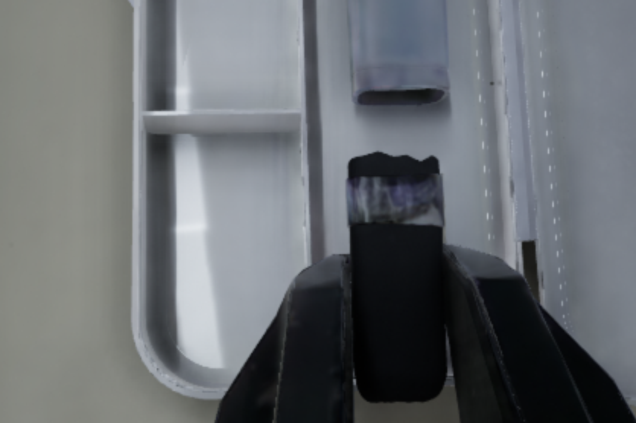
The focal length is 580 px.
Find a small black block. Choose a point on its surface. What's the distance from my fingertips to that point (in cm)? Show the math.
Where the fingertips would meet: at (391, 261), depth: about 10.7 cm
Small black block: at (393, 324), depth: about 9.3 cm
Ahead = object depth - fingertip depth = 9.3 - 10.7 = -1.4 cm
Right of the fingertips: about -0.1 cm
Down from the fingertips: about 0.8 cm
Distance = sqrt(ahead^2 + right^2 + down^2) = sqrt((-1.4)^2 + (-0.1)^2 + 0.8^2) = 1.6 cm
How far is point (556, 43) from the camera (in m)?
0.14
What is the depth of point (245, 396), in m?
0.07
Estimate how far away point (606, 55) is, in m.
0.12
